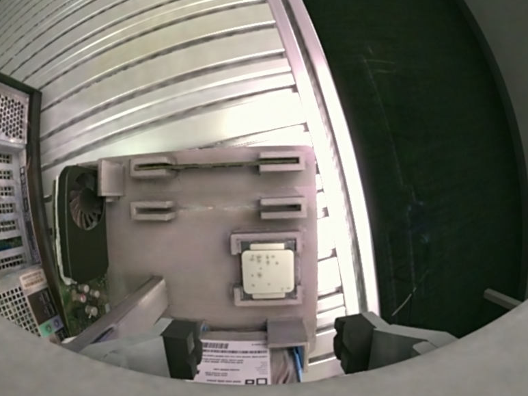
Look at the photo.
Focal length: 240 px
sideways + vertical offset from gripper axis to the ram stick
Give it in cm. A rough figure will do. left: 4 cm, then up: 8 cm
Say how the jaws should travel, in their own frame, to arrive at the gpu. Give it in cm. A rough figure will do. left: 14 cm, then up: 2 cm, then forward: 6 cm
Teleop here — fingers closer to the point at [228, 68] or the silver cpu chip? the silver cpu chip
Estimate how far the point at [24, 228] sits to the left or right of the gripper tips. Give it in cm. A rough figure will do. left: 29 cm
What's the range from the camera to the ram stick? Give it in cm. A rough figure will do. 18 cm
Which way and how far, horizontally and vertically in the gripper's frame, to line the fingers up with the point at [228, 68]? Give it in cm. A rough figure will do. left: 4 cm, then up: 20 cm
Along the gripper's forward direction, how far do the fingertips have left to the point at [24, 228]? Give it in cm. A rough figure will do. 11 cm
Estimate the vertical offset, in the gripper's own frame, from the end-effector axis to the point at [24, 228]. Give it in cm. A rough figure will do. up: 2 cm
